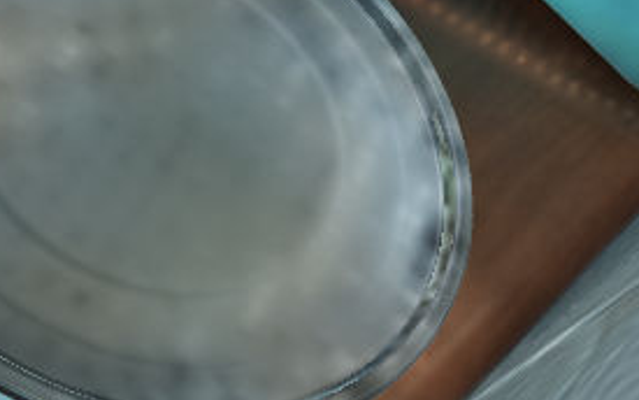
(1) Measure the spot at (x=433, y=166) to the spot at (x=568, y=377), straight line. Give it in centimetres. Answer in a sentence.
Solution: The distance from the spot at (x=433, y=166) to the spot at (x=568, y=377) is 2.7 centimeters.
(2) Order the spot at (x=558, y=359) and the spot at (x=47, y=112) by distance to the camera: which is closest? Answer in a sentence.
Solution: Of the spot at (x=558, y=359) and the spot at (x=47, y=112), the camera is closer to the spot at (x=47, y=112).
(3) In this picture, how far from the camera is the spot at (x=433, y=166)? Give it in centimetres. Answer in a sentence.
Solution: The camera sees the spot at (x=433, y=166) at a depth of 12.7 centimeters.
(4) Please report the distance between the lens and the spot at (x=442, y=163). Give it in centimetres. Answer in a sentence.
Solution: The estimated depth of the spot at (x=442, y=163) from the camera is 12.8 centimeters.
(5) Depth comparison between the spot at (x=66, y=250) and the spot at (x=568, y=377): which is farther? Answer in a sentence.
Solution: Between the spot at (x=568, y=377) and the spot at (x=66, y=250), the one that lies farther from the camera is the spot at (x=568, y=377).
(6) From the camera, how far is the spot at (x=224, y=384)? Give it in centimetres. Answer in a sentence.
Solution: The spot at (x=224, y=384) has a depth from the camera of 10.4 centimeters.
